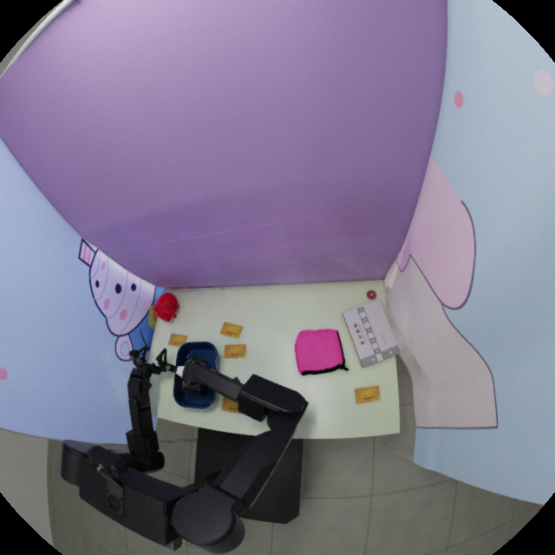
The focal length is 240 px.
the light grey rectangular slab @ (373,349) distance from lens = 0.790 m
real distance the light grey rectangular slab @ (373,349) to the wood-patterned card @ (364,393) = 0.161 m
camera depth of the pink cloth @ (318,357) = 0.813 m
